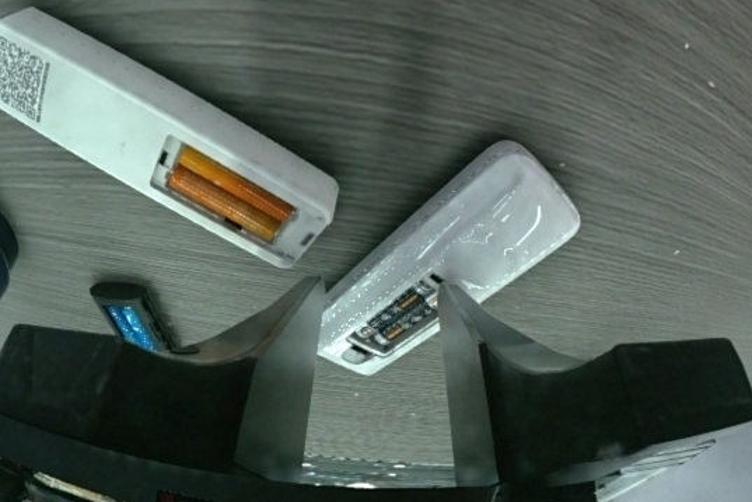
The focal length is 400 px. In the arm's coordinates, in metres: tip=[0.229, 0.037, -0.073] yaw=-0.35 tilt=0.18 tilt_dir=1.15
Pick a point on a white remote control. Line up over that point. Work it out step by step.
White remote control: pixel (93, 115)
Where the gripper would land: (380, 231)
Gap right in the picture: about -0.094 m
Gap up in the picture: about 0.069 m
Picture right, in the arm's axes = (cos(yaw), sin(yaw)) = (cos(-0.35), sin(-0.35)) = (0.939, -0.343)
Picture up, in the arm's axes = (-sin(yaw), cos(yaw)) = (0.343, 0.939)
Move = gap right * picture right + gap up * picture up = -0.094 * (0.939, -0.343) + 0.069 * (0.343, 0.939) = (-0.065, 0.097) m
Goal = tip + move = (0.229, 0.037) + (-0.065, 0.097) = (0.164, 0.134) m
Distance to move = sqrt((-0.065)^2 + 0.097^2) = 0.117 m
Lined up before the move (within 0.02 m)? 0.117 >= 0.02, so no
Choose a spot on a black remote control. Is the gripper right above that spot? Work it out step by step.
Black remote control: pixel (140, 304)
Where the gripper would land: (380, 231)
Gap right in the picture: about -0.123 m
Gap up in the picture: about -0.035 m
Picture right, in the arm's axes = (cos(yaw), sin(yaw)) = (cos(-0.35), sin(-0.35)) = (0.939, -0.343)
Picture up, in the arm's axes = (-sin(yaw), cos(yaw)) = (0.343, 0.939)
Move = gap right * picture right + gap up * picture up = -0.123 * (0.939, -0.343) + (-0.035) * (0.343, 0.939) = (-0.128, 0.009) m
Goal = tip + move = (0.229, 0.037) + (-0.128, 0.009) = (0.101, 0.046) m
Distance to move = sqrt((-0.128)^2 + 0.009^2) = 0.128 m
Lined up (within 0.02 m)? 0.128 >= 0.02, so no
